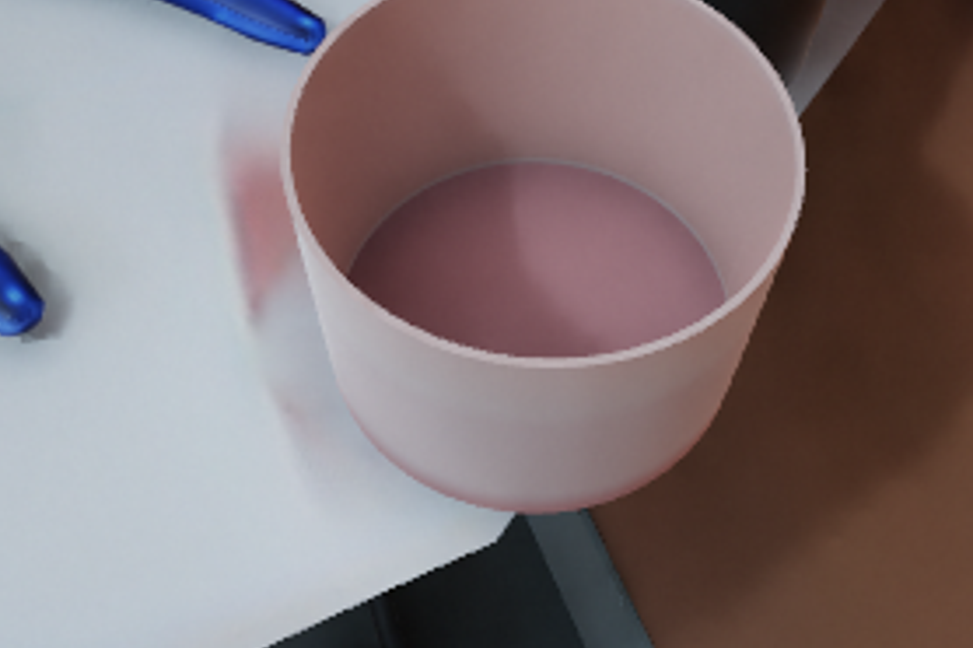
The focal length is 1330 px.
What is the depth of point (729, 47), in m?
0.199
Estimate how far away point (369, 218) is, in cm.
22.1
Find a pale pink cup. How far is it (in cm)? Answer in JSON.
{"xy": [495, 131], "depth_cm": 22.8}
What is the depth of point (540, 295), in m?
0.221
